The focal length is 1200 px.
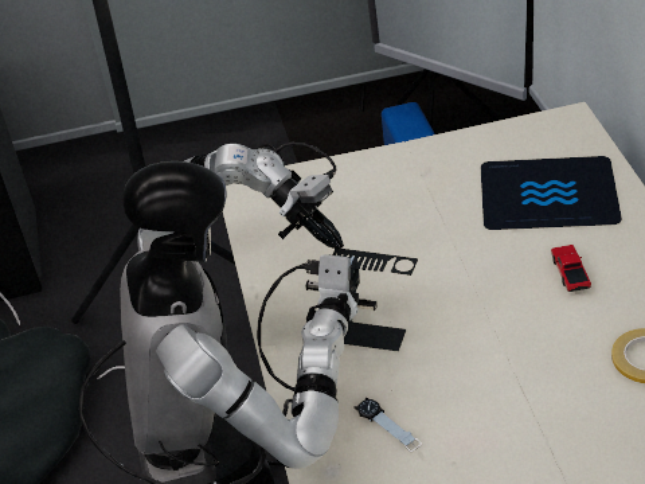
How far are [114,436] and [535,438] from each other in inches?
56.24

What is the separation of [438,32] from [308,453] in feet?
5.875

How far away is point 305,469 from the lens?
1866 millimetres

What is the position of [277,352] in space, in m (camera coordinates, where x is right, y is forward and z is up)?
(-0.077, 2.067, -0.190)

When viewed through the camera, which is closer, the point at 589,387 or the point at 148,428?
the point at 148,428

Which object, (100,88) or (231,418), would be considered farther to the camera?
(100,88)

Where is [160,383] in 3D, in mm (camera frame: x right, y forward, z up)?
(-233, 1738, -204)

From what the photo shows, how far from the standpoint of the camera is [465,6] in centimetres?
310.6

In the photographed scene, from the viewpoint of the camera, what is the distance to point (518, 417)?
1896 millimetres

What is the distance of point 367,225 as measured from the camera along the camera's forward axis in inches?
90.55

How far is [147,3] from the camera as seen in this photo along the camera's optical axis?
3.562m

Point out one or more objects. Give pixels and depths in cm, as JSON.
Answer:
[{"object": "yellow tape roll", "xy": [624, 367], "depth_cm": 193.5}, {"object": "red toy car", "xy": [570, 260], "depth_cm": 211.1}, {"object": "black stand", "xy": [383, 338], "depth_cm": 206.1}, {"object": "black pole", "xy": [117, 88], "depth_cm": 262.0}]

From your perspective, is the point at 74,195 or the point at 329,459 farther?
the point at 74,195

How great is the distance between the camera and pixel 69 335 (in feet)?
10.114

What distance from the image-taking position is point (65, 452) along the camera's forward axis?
2.903 meters

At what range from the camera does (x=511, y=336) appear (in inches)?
79.99

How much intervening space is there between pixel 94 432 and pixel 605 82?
59.00 inches

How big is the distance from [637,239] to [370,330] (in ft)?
1.729
